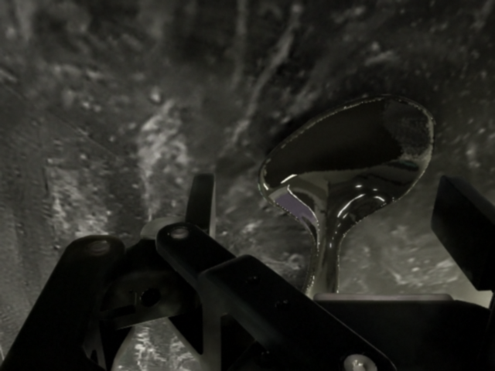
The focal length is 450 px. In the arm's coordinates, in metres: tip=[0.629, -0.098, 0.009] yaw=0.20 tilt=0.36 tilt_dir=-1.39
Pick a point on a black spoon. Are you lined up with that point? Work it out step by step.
Black spoon: at (347, 172)
Going straight down, the gripper lands at: (318, 172)
Error right in the image ≈ 0.011 m
Error up in the image ≈ 0.000 m
Image right, in the arm's axes = (cos(yaw), sin(yaw)) = (cos(0.20), sin(0.20)) = (0.980, 0.199)
Image up, in the arm's axes = (-sin(yaw), cos(yaw)) = (-0.199, 0.980)
Move = error right · image right + error up · image up = 0.011 · (0.980, 0.199) + 0.000 · (-0.199, 0.980) = (0.011, 0.002) m
Goal = tip + move = (0.629, -0.098) + (0.011, 0.002) = (0.640, -0.096) m
Length of the move = √(0.011² + 0.002²) = 0.011 m
Lined up (within 0.02 m)? 0.011 < 0.02, so yes
